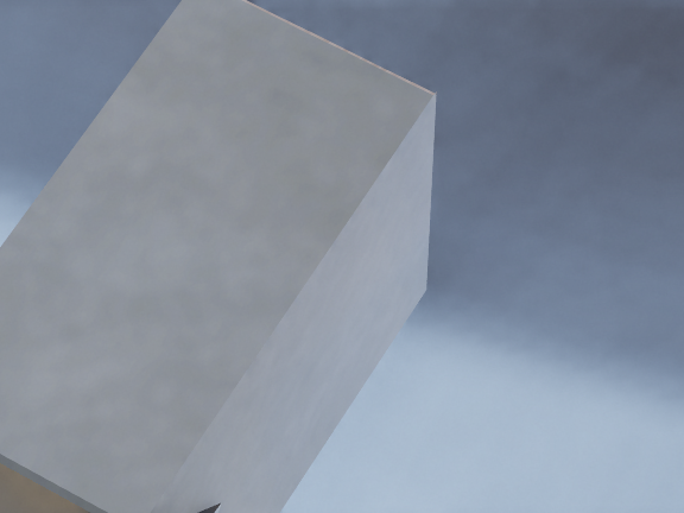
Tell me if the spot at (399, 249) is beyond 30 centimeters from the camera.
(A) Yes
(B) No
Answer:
A
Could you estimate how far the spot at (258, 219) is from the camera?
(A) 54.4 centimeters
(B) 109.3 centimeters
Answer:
A
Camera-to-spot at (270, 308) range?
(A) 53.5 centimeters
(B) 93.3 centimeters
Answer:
A
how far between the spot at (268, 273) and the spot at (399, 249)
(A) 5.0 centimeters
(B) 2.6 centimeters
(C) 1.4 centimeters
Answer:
A
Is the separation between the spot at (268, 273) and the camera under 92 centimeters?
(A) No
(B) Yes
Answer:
B
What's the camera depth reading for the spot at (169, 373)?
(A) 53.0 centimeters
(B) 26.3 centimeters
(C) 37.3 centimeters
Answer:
A
